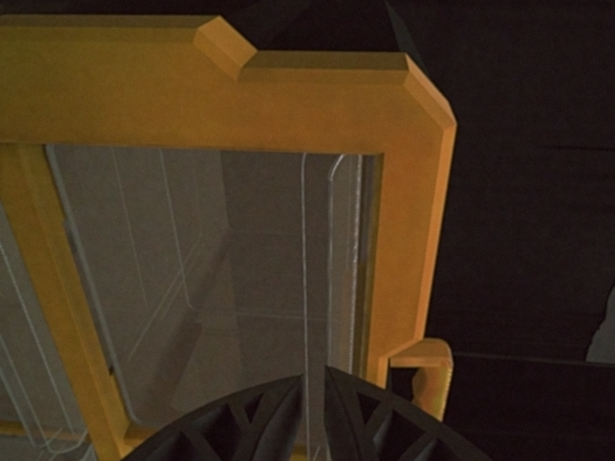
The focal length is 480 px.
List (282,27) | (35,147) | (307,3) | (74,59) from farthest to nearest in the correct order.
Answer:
1. (307,3)
2. (282,27)
3. (35,147)
4. (74,59)

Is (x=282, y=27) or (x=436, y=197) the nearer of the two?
(x=436, y=197)

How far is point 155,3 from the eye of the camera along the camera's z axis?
0.139m

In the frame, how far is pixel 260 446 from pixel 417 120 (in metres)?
0.066

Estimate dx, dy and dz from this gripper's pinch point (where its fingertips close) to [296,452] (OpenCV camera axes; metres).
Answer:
(-0.005, 0.037, 0.048)

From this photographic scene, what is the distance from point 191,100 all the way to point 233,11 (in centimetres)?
3.7

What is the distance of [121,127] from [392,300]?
0.240 feet

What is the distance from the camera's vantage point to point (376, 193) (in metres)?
0.103

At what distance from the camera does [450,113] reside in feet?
0.316

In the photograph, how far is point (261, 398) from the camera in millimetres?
99

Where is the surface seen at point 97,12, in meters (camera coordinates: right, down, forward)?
(-0.053, -0.055, 0.120)

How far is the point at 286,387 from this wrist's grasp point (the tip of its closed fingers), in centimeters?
1.4

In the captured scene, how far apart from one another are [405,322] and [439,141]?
0.156 ft

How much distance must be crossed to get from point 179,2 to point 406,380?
201.9 centimetres

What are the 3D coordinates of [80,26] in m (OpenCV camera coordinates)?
(-0.044, -0.040, 0.093)

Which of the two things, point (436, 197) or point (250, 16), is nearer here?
point (436, 197)

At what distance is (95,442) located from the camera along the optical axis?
0.170 metres

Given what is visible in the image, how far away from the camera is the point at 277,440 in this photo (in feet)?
0.305

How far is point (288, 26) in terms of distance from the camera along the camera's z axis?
0.146 metres

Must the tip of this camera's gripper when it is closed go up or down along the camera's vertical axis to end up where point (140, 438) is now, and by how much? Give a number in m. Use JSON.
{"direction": "down", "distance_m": 0.035}

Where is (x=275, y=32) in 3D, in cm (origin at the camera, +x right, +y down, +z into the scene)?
(-0.9, -5.5, 13.1)

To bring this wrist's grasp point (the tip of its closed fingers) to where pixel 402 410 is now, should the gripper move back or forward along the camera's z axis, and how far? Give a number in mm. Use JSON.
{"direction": "back", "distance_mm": 28}

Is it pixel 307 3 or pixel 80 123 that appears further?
pixel 307 3

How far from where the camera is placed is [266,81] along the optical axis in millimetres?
92

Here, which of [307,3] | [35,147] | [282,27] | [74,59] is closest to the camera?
[74,59]

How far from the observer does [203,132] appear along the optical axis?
0.099m
